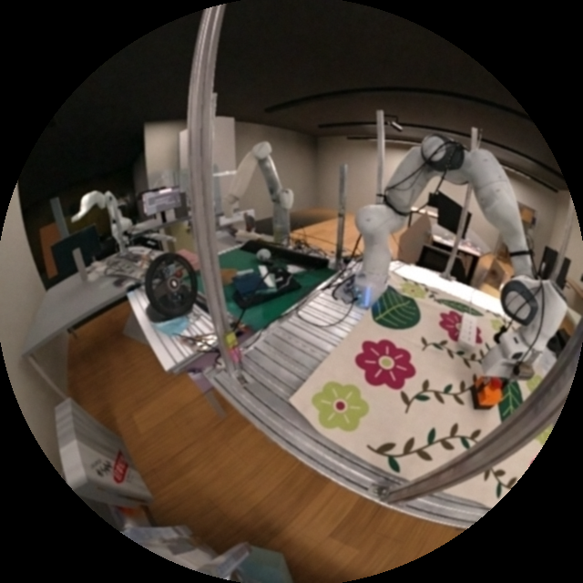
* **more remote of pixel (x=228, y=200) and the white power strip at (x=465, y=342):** pixel (x=228, y=200)
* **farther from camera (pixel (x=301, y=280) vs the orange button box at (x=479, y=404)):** pixel (x=301, y=280)
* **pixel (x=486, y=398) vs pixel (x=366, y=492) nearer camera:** pixel (x=366, y=492)
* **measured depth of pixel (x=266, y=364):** 0.552 m
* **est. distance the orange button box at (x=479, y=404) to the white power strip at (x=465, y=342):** 0.265 m
